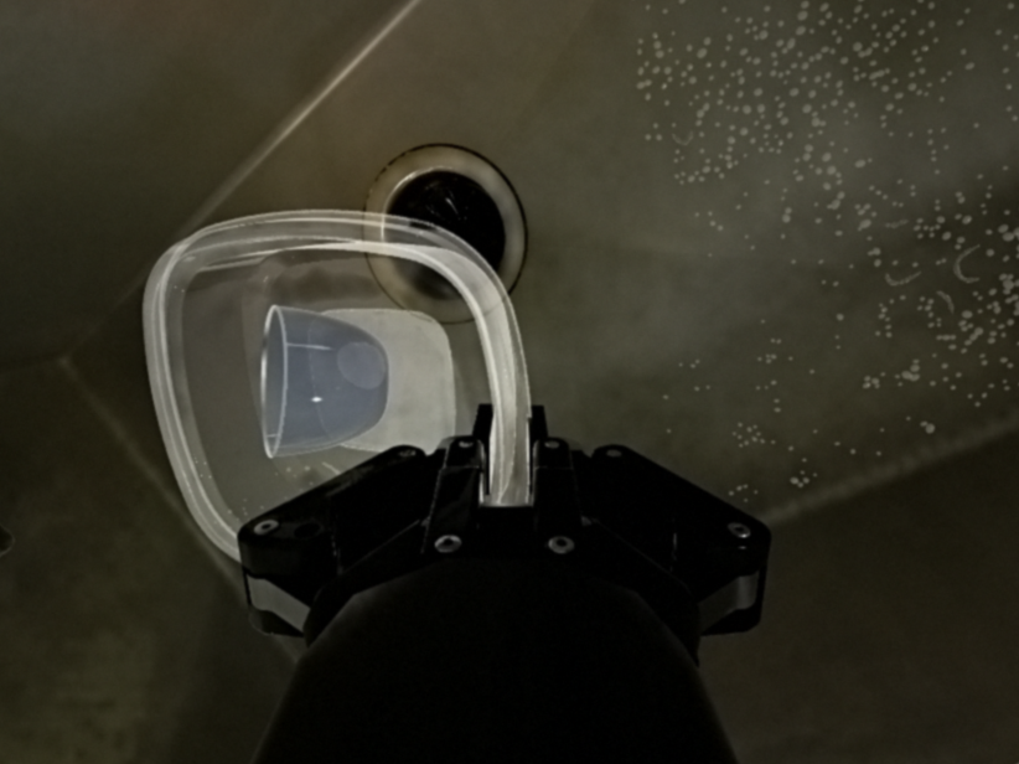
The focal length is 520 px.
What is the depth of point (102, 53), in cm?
21.9
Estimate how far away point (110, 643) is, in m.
0.378
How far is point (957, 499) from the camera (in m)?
0.263
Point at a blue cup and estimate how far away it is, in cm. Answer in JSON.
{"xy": [310, 377], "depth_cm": 20.1}
